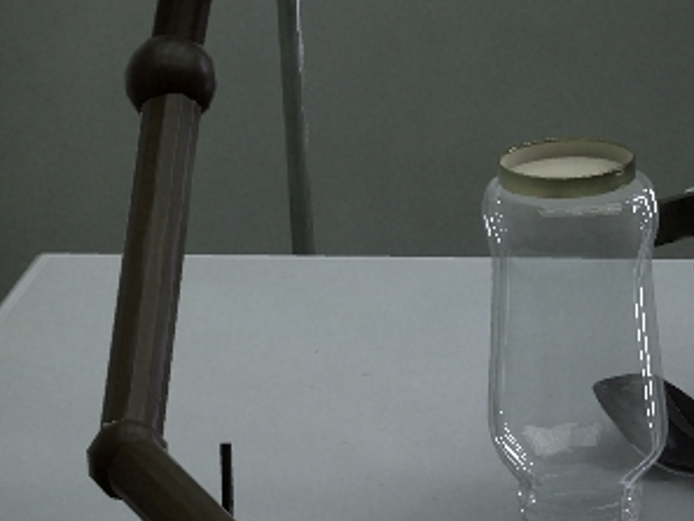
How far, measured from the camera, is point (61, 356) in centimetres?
223.6

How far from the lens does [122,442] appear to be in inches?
48.17

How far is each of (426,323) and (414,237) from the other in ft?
1.76

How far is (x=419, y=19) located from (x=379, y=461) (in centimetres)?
72.8

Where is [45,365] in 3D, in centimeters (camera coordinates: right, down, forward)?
(-16.6, 5.8, 222.3)

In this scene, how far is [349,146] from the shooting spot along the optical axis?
9.114ft

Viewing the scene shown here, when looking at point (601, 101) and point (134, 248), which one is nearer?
point (134, 248)

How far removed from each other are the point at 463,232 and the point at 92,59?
0.28m

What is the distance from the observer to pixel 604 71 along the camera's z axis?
2727mm

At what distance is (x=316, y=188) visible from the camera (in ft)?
9.16

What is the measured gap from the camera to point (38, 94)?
9.213 ft

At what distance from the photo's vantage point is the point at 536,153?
1.96 metres

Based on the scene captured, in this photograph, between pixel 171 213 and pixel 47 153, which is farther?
pixel 47 153

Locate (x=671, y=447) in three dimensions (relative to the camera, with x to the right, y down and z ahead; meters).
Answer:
(0.164, 0.094, 2.042)

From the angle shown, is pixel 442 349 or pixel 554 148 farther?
pixel 442 349

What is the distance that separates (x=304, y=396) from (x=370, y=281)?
0.18 metres

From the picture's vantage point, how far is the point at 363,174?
9.130ft
